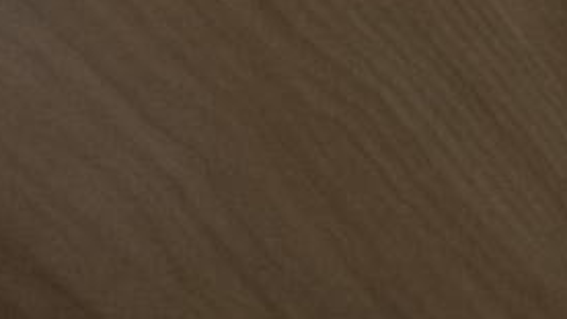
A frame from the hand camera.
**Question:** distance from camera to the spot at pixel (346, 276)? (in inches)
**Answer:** It's about 19.5 inches away.

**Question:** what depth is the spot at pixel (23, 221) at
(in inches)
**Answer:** Depth: 18.1 inches.

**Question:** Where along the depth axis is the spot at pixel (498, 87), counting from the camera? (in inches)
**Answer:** I'd estimate 18.0 inches.

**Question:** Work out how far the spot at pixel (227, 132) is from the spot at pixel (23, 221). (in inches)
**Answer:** I'd say 3.7 inches.

